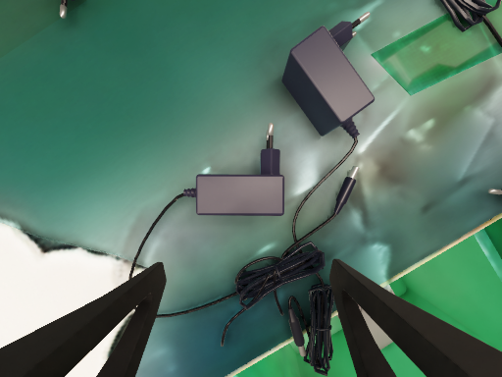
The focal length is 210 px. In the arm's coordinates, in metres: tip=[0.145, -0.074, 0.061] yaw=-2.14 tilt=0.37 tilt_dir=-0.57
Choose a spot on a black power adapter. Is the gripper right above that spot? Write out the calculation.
Black power adapter: pixel (236, 194)
Spot straight below the gripper: (249, 234)
Gap right in the image ≈ -0.008 m
Gap up in the image ≈ 0.037 m
Image right, in the arm's axes = (cos(yaw), sin(yaw)) = (cos(-2.14), sin(-2.14)) = (-0.539, -0.842)
Image up, in the arm's axes = (-sin(yaw), cos(yaw)) = (0.842, -0.539)
Move = gap right · image right + gap up · image up = -0.008 · (-0.539, -0.842) + 0.037 · (0.842, -0.539) = (0.035, -0.013) m
New position = tip + move = (0.145, -0.074) + (0.035, -0.013) = (0.180, -0.087) m
Distance to move = √(0.035² + (-0.013)²) = 0.037 m
Lined up (within 0.02 m)? 0.037 ≥ 0.02, so no
